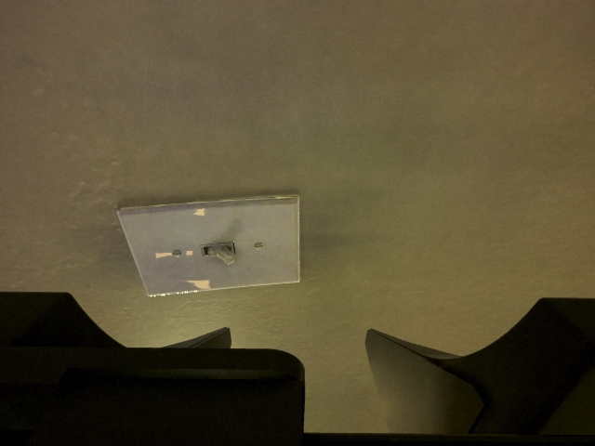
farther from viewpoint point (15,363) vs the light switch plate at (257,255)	light switch plate at (257,255)
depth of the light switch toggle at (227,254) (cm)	21
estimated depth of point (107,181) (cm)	19
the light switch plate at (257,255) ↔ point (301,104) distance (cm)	11
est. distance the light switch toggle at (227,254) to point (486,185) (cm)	20
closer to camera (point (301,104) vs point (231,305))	point (301,104)
